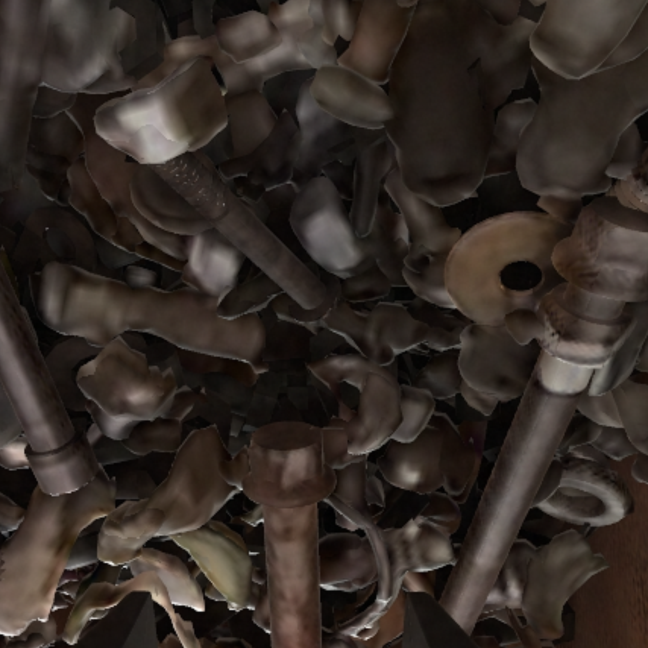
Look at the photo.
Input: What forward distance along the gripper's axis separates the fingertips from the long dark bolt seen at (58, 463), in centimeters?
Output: ~3.3 cm
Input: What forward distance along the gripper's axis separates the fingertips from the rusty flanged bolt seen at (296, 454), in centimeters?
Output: ~3.1 cm
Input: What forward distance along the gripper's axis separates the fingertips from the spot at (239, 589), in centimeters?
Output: ~3.5 cm
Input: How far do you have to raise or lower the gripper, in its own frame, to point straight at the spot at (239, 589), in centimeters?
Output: 2.5 cm down
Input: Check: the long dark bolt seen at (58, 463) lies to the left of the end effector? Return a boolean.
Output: True
